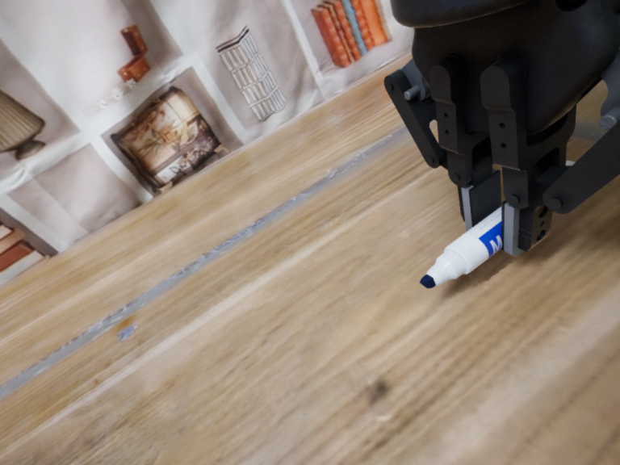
Is it more than 50cm from the camera to the spot at pixel <328, 266>?
Answer:
no
What's the range from the camera to the spot at pixel <290, 444>? Measure in cm.
Answer:
17
I want to know how far the spot at pixel <313, 317> is from the camera. Measure in cm.
Answer:
23
How much larger is the depth of the spot at pixel <240, 379> than that of the spot at pixel <273, 464>? Measure in cm.
Answer:
5
The spot at pixel <64, 442> is how far from the camera? Measure in cm.
Answer:
23
I need to know: is the spot at pixel <104, 446> over 12cm from the camera?
Answer:
yes
